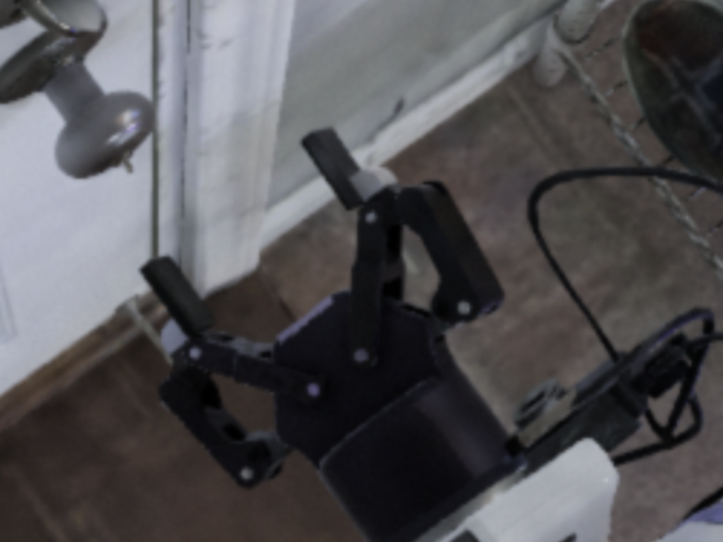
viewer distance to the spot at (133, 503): 2.50 metres
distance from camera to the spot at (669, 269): 2.54 metres
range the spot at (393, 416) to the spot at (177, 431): 1.13 metres
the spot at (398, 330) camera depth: 1.41 metres
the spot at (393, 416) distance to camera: 1.39 metres
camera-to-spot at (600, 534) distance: 1.39 metres
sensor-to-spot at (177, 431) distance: 2.51 metres
